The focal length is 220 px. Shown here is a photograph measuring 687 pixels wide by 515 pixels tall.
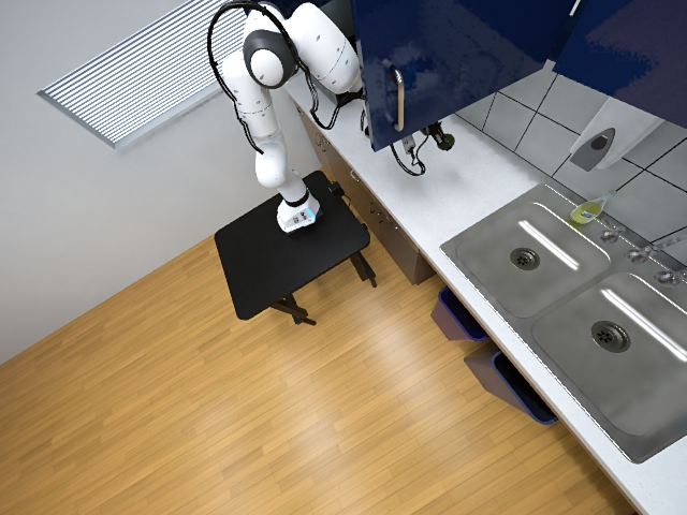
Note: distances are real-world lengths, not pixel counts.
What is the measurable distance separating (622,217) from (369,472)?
6.115 ft

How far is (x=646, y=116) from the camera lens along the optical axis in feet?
1.907

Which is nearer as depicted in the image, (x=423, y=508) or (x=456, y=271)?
(x=456, y=271)

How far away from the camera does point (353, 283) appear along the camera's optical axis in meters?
1.949

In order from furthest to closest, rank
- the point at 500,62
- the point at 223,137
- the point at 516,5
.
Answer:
the point at 223,137 > the point at 500,62 > the point at 516,5

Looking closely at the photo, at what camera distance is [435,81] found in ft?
1.395

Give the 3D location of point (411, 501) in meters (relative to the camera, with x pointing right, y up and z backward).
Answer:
(0.409, -1.466, -1.336)

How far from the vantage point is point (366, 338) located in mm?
1750

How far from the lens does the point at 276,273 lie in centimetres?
111.4

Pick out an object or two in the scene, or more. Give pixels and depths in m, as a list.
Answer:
- yellow dish soap bottle (583, 215): 0.835 m

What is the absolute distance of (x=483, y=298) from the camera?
2.807 feet

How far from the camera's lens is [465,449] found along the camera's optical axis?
4.496ft

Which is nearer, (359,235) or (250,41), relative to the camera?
(250,41)

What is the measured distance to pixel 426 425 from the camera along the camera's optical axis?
1.458 metres

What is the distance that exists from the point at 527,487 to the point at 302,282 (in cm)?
170.9

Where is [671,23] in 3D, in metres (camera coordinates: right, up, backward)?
(0.491, 0.351, -0.333)

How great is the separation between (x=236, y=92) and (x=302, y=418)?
1934 millimetres

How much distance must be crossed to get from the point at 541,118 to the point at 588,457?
70.84 inches
